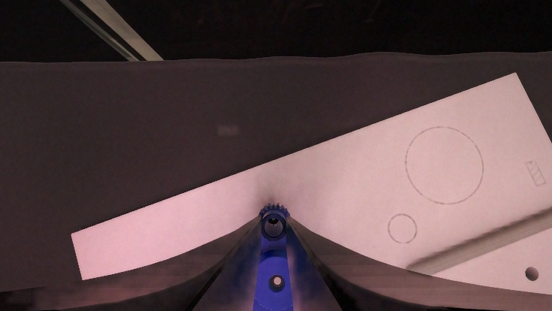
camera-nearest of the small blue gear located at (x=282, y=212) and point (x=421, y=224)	small blue gear located at (x=282, y=212)
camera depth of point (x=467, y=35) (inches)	27.8
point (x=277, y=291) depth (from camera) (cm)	10.7
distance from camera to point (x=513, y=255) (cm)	11.5
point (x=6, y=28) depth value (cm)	45.9
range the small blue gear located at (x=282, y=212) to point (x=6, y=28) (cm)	89.5
